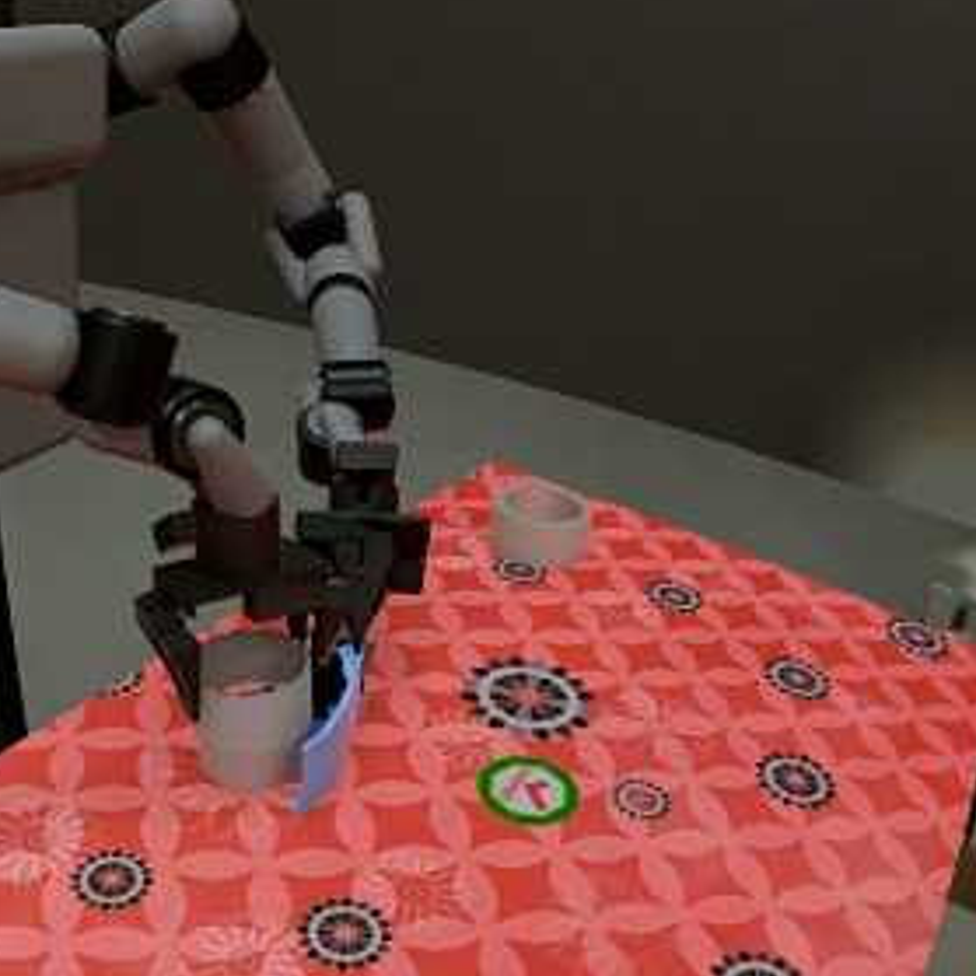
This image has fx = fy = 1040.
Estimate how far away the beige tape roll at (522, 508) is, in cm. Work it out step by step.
Physical span ~ 10.0 cm
Opposite edges: (489, 524), (591, 524)
Span in pixels = 591 - 489 = 102 px
Depth = focal length * physical span / span in pixels = 1040 * 10.0 / 102 = 102.0 cm
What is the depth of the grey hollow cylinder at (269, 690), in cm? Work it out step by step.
Physical span ~ 7.3 cm
Opposite edges: (200, 690), (311, 690)
Span in pixels = 311 - 200 = 111 px
Depth = focal length * physical span / span in pixels = 1040 * 7.3 / 111 = 68.4 cm
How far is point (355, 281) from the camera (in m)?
0.970
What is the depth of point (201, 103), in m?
0.882
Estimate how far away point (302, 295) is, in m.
1.021
